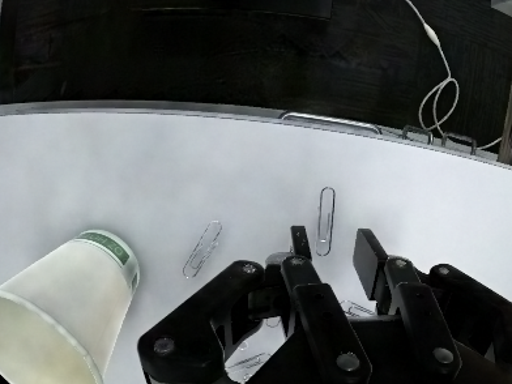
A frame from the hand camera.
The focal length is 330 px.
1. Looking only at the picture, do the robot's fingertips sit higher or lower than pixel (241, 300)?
higher
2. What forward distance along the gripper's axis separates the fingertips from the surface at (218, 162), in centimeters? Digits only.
4.0
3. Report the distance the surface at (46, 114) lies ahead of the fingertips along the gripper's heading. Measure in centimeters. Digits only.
4.1
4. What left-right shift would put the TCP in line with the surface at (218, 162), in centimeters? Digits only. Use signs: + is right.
-6.3
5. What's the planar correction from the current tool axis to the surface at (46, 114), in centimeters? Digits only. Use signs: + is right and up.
(-18.6, +7.4)
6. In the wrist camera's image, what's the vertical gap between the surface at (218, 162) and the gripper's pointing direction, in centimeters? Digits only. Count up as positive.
+3.4
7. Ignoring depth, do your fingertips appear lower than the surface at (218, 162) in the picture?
yes
